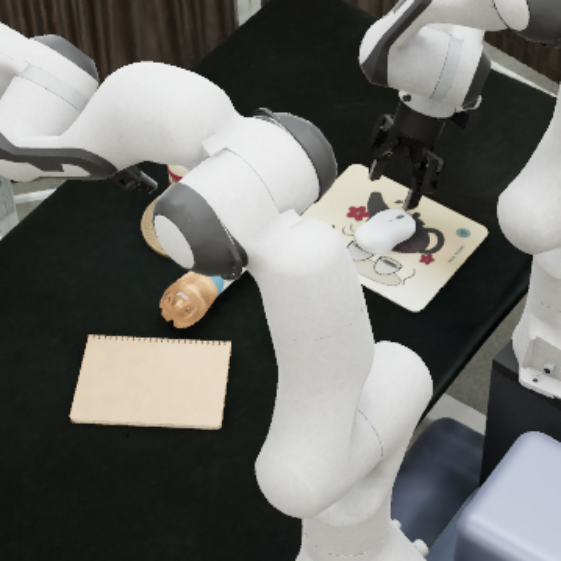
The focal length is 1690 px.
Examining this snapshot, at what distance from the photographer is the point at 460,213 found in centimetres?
268.7

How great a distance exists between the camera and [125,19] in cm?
328.7

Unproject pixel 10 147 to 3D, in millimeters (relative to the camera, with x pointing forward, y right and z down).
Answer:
(2044, -327, -161)

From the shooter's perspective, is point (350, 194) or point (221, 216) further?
point (350, 194)

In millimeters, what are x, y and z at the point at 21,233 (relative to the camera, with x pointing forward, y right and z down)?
(2684, -411, -74)

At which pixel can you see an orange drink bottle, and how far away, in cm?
(196,302), 250.8 cm

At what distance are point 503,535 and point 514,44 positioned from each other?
171.0cm

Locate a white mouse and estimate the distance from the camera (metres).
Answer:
[386,232], 2.621 metres

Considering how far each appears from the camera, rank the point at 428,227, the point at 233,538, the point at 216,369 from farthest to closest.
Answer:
1. the point at 428,227
2. the point at 216,369
3. the point at 233,538

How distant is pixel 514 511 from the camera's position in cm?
228.4

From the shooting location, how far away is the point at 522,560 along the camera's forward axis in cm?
224.6

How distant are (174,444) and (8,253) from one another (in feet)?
1.511

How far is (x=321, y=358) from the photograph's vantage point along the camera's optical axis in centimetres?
184.4

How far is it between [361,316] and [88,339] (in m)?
0.777

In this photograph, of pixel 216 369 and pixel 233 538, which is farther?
pixel 216 369

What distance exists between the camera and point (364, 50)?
2.368 m

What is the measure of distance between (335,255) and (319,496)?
29.5 centimetres

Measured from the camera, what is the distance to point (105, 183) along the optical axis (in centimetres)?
275.1

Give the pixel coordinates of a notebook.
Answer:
(119, 397)

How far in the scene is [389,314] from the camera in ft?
8.379
